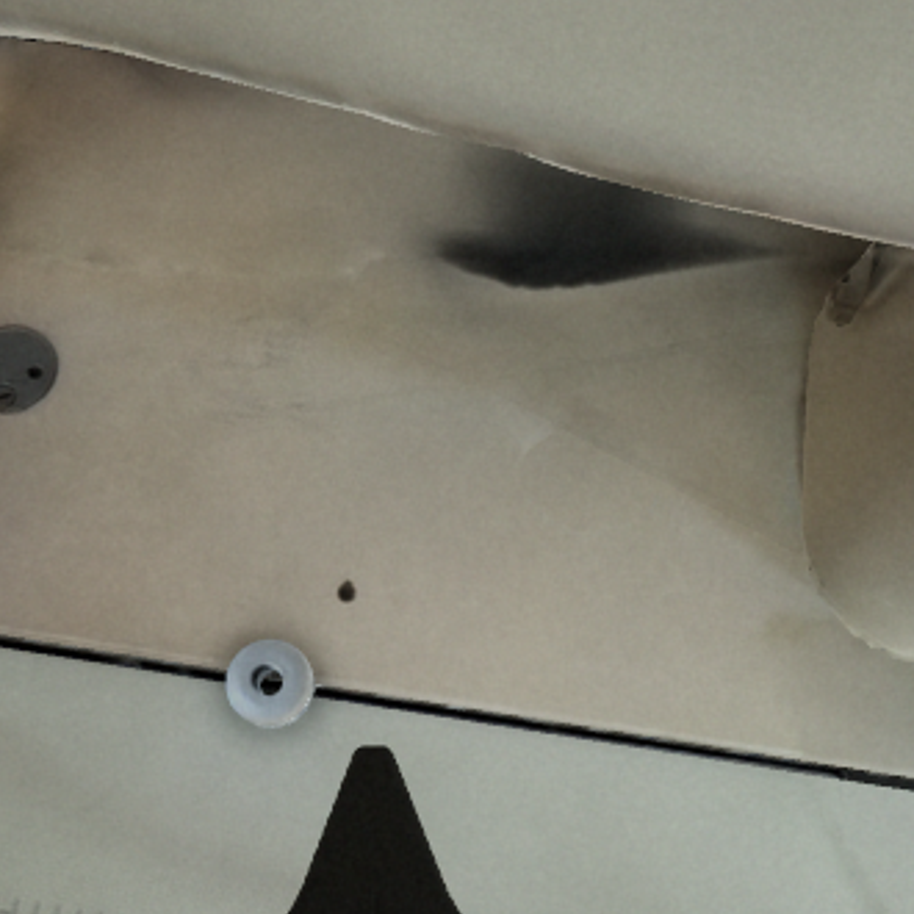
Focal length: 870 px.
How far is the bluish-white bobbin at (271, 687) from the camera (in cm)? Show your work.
True span ≈ 2.1 cm
Edges: (271, 639), (271, 727)
Span in the image = 727 − 639 = 88 px
Distance = focal length × true span / span in the image = 870 × 2.1 / 88 = 20.8 cm
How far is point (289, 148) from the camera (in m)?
0.252
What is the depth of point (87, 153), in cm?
25.1
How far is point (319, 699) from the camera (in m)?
0.217
